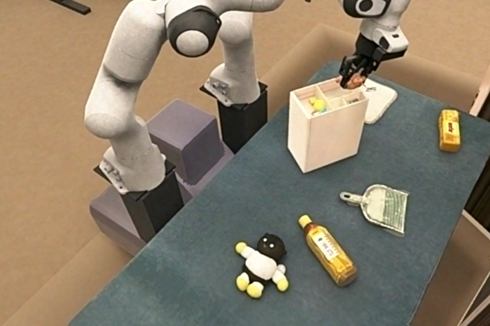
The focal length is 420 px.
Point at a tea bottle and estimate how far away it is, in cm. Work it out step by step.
Position in the image: (328, 252)
Edges: (307, 224), (351, 281)
Apparent span = √((351 − 307)² + (281 − 224)²) = 72 px
True span ≈ 19.3 cm
Distance from the camera = focal length × true span ÷ apparent span = 420 × 19.3 ÷ 72 = 112.6 cm
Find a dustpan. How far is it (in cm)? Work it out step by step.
Position in the image: (374, 207)
Edges: (342, 200), (404, 214)
Apparent span = √((404 − 342)² + (214 − 200)²) = 64 px
True span ≈ 18.9 cm
Distance from the camera = focal length × true span ÷ apparent span = 420 × 18.9 ÷ 64 = 124.0 cm
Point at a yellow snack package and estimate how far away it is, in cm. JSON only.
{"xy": [446, 145], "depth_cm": 140.7}
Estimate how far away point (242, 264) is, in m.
1.16
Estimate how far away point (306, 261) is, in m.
1.16
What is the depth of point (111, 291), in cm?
110.4
